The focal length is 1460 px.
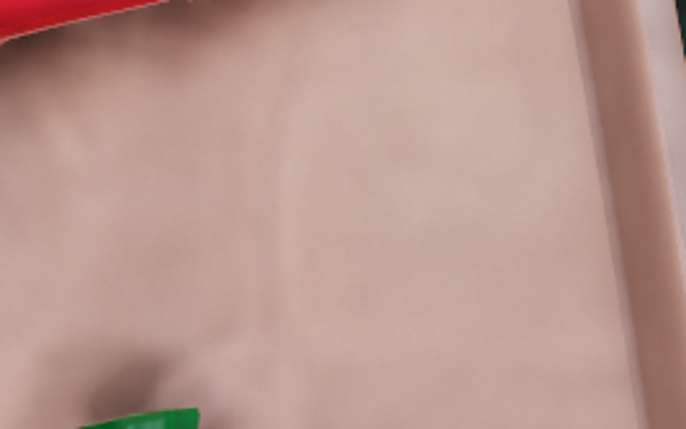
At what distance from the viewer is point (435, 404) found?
25.3 centimetres

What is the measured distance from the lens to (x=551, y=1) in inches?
9.60

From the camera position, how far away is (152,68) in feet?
0.794

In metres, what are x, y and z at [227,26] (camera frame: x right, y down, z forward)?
(-0.019, -0.031, 0.242)

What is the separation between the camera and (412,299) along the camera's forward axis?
0.250 metres

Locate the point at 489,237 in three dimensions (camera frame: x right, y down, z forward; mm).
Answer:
(25, 4, 249)

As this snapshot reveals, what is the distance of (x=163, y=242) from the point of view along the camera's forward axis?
0.246 metres

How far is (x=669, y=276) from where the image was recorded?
24.4 centimetres

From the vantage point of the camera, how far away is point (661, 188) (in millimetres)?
241

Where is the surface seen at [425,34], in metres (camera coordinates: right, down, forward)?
(0.014, -0.030, 0.244)

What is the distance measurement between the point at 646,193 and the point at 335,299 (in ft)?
0.179

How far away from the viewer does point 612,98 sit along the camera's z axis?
244 mm

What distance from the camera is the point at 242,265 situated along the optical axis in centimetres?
24.8
